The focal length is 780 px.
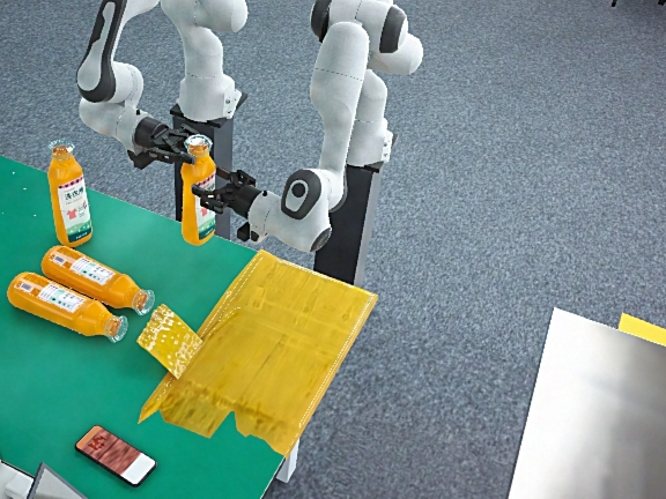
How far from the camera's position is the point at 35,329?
175.7cm

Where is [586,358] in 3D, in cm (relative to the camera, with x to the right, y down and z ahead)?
(56.0, 24.2, 176.6)

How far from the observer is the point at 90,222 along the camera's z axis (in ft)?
6.515

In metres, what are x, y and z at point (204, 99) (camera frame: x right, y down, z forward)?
(-0.382, -0.444, 2.303)

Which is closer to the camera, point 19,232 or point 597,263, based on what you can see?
point 19,232

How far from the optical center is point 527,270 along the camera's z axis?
3184mm

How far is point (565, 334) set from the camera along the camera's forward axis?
1816 millimetres

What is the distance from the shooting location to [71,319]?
1728 mm

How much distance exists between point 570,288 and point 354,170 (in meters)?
1.293

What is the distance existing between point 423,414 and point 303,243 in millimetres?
1090

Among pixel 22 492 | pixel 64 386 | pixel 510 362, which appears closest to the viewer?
pixel 22 492

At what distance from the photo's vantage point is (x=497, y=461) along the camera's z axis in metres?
2.477

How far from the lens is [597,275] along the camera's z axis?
3209mm

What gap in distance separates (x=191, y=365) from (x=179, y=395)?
0.083 m

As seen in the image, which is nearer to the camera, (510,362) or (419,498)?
(419,498)

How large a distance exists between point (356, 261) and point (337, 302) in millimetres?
549

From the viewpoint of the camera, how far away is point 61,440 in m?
1.548

